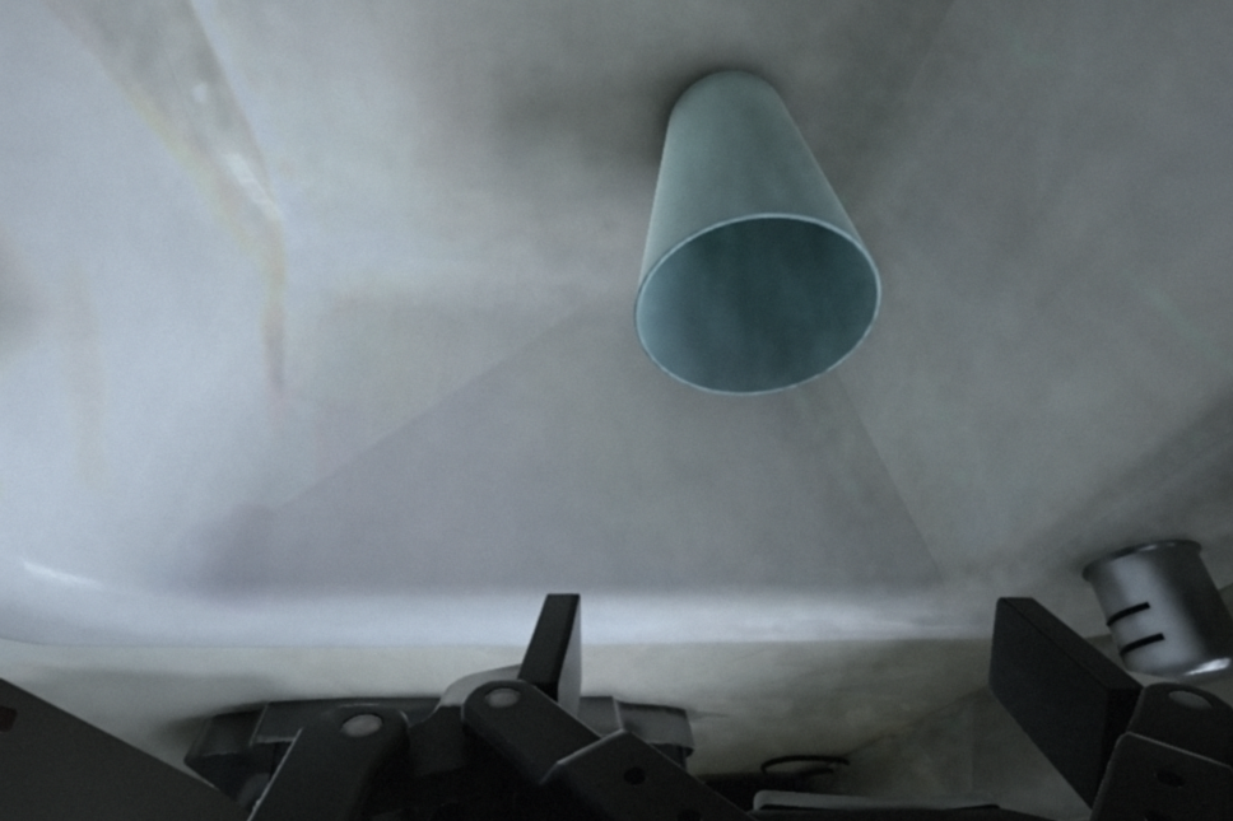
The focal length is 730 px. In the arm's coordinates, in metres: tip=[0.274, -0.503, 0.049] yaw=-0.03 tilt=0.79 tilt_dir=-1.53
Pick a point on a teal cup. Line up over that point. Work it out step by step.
Teal cup: pixel (754, 237)
Where the gripper would land: (711, 223)
Gap right in the picture ≈ 0.034 m
Gap up in the picture ≈ -0.072 m
Picture right, in the arm's axes = (cos(yaw), sin(yaw)) = (cos(-0.03), sin(-0.03)) = (1.000, -0.030)
Picture up, in the arm's axes = (-sin(yaw), cos(yaw)) = (0.030, 1.000)
Move = gap right · picture right + gap up · picture up = 0.034 · (1.000, -0.030) + (-0.072) · (0.030, 1.000) = (0.032, -0.073) m
Goal = tip + move = (0.274, -0.503) + (0.032, -0.073) = (0.306, -0.576) m
Distance to move = √(0.032² + (-0.073)²) = 0.080 m
Already lined up (within 0.02 m)? 0.080 ≥ 0.02, so no
